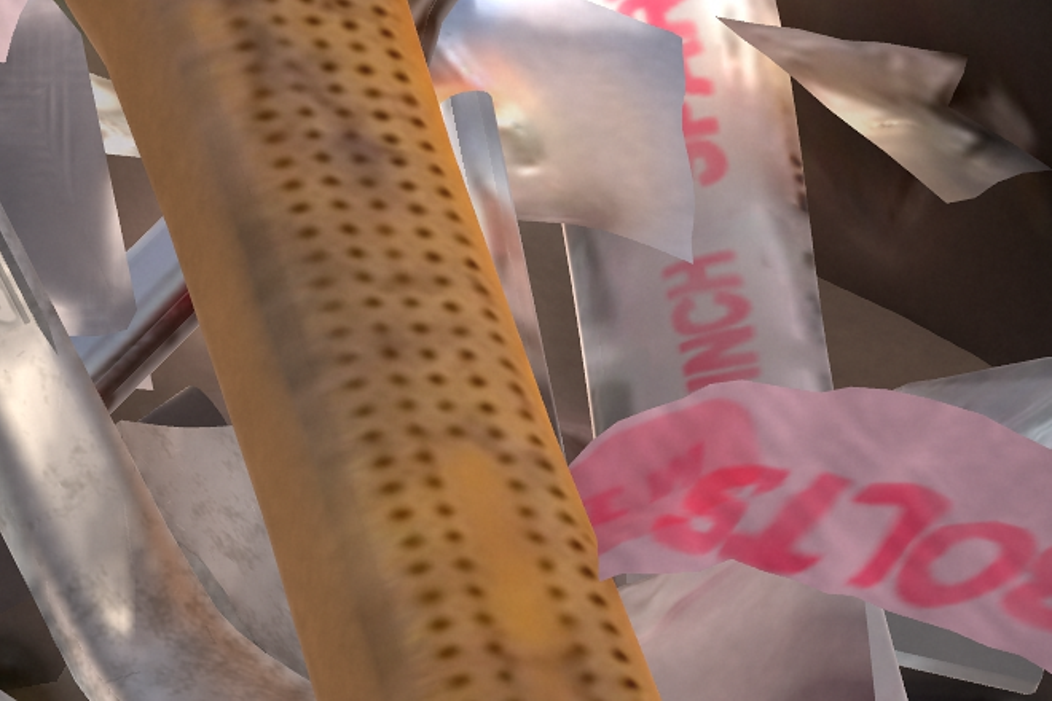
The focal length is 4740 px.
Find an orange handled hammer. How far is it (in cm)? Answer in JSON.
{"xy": [490, 552], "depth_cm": 48.9}
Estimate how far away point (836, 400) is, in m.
0.507
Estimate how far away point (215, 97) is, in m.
0.548
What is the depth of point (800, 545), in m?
0.487
